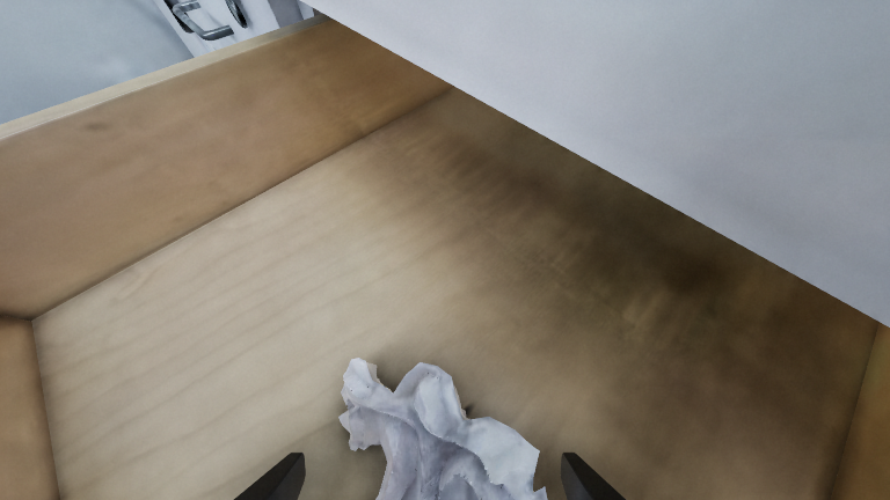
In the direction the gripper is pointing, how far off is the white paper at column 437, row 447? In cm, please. 0.9
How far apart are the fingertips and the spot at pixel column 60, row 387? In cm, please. 20.2
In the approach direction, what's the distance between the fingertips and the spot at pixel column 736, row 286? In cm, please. 7.9
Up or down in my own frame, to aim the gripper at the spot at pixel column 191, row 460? down
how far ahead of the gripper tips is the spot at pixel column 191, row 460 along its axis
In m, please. 0.029
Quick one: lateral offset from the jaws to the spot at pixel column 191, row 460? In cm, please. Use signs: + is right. -11.3
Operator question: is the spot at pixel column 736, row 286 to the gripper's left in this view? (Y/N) N
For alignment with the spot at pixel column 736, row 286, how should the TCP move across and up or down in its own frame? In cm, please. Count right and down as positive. 18.0, -4.0
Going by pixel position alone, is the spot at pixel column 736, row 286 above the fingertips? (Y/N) Y
